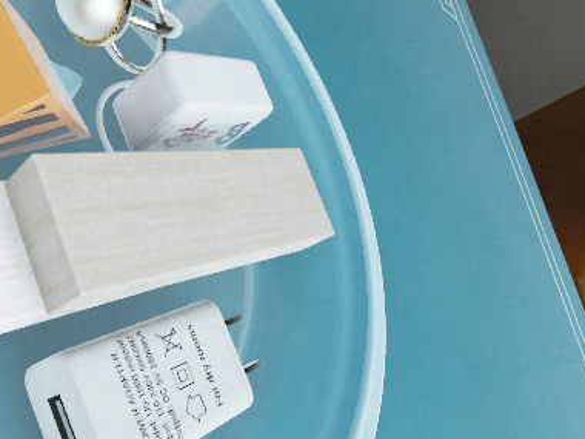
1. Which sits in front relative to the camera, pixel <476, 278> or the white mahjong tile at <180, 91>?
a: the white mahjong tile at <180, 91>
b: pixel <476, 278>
a
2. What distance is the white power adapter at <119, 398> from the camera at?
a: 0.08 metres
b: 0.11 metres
b
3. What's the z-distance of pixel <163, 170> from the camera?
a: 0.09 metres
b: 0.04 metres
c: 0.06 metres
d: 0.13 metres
d
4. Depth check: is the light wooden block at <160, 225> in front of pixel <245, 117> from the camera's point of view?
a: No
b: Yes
b
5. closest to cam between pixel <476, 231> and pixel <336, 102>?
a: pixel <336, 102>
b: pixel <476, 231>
a
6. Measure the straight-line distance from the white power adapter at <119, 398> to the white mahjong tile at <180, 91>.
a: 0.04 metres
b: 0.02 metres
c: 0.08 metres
c
